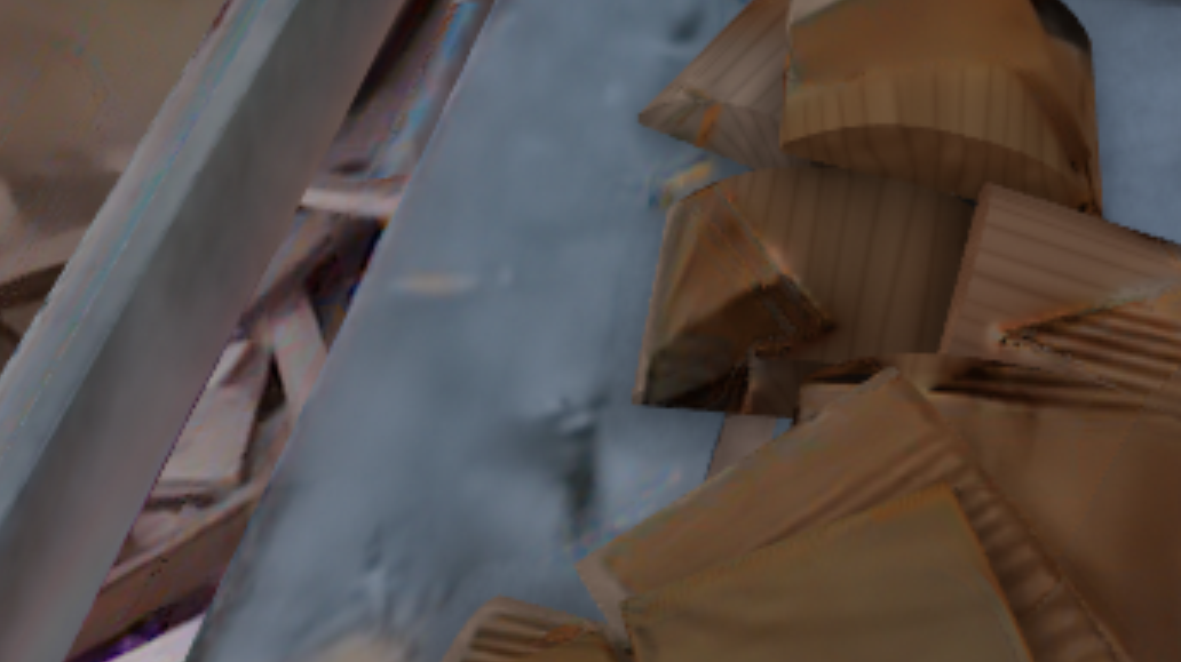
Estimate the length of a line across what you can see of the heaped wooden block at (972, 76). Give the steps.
True size ≈ 11.8 cm
Edges: (786, 51), (1094, 94)
Size in pixels = sqrt((1094 - 786)^2 + (94 - 51)^2) = 311 px
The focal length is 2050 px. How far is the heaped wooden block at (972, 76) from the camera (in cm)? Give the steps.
Distance = focal length * true size / size in pixels = 2050 * 11.8 / 311 = 77.8 cm
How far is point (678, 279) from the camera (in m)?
0.74
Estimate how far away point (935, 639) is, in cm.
52.7
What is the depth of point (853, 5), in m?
0.76
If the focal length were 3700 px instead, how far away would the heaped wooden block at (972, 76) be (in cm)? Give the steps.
Distance = focal length * true size / size in pixels = 3700 * 11.8 / 311 = 140.4 cm
